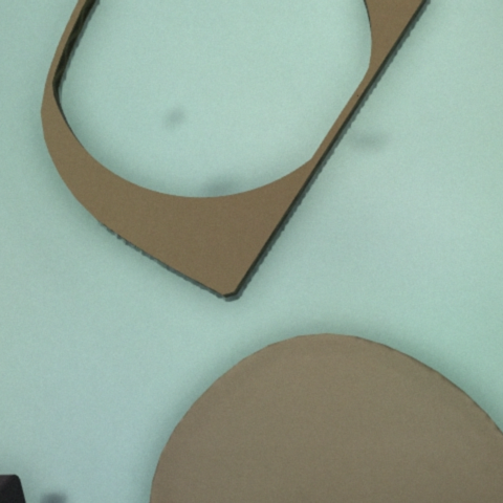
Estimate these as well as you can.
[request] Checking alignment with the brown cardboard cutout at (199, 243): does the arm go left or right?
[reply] Left.
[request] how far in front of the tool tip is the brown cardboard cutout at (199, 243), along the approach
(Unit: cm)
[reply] 3.0 centimetres.
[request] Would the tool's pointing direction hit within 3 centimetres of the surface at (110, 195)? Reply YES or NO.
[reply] NO.
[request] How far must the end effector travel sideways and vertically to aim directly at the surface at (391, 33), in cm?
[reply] 1.1 centimetres right, 5.0 centimetres up.
